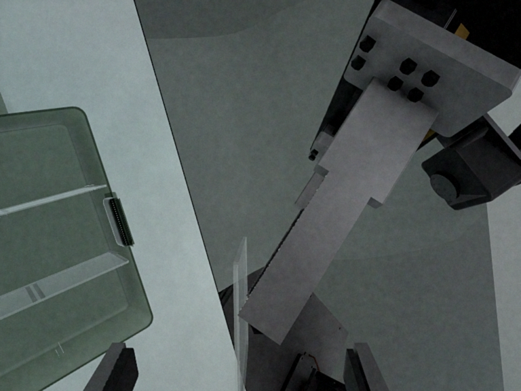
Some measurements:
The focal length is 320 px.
sideways and vertical correction to aim the gripper at the clear short divider @ (238, 256) (cm)? Positive means right and up.
[0.0, 3.4]

sideways and vertical correction to aim the gripper at the surface at (503, 147) (cm)? Positive means right and up.
[9.3, 6.0]

sideways and vertical correction to aim the gripper at the surface at (397, 88) (cm)? Positive means right and up.
[4.5, 8.1]

Moving forward 2cm along where it's aimed, does the hand stay short of the clear short divider @ (238, 256)? Reply YES or NO.
NO

Under 12cm from my fingertips to the clear long divider @ (17, 303)? Reply YES or NO.
NO

